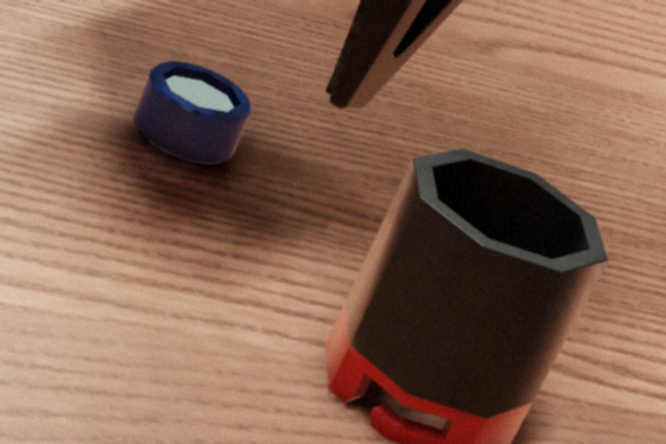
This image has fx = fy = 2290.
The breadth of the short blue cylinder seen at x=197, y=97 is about 0.9 in.
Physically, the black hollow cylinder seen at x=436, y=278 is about 2.3 in in length.
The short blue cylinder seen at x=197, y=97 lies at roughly 19.8 in from the camera.
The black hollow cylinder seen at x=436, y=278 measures 1.6 in across.
